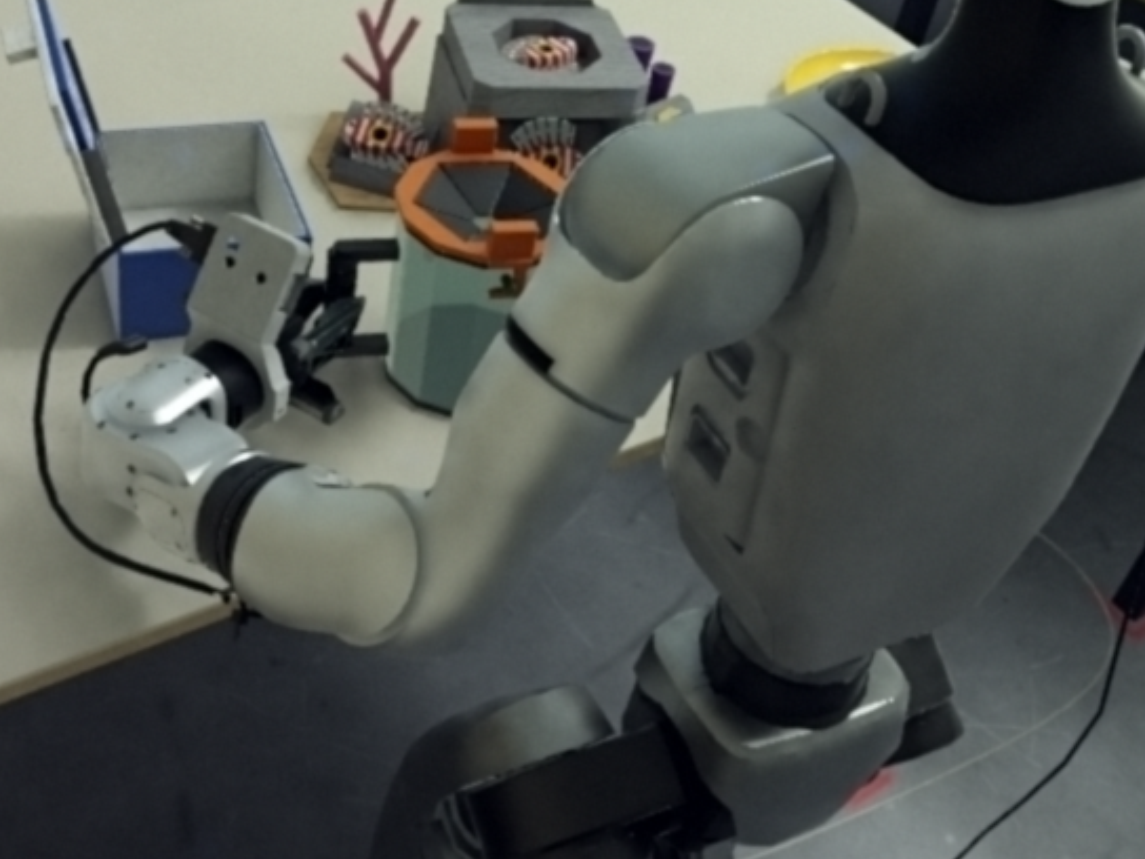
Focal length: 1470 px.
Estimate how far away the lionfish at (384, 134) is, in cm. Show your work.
Physical span ≈ 6.0 cm
Edge pixels: (345, 124), (426, 146)
Span in pixels = √((426 - 345)² + (146 - 124)²) = 84 px
Depth = focal length × physical span / span in pixels = 1470 × 6.0 / 84 = 105.0 cm
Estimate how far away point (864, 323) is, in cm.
56.7
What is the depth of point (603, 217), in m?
0.566
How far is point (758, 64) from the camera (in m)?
1.300
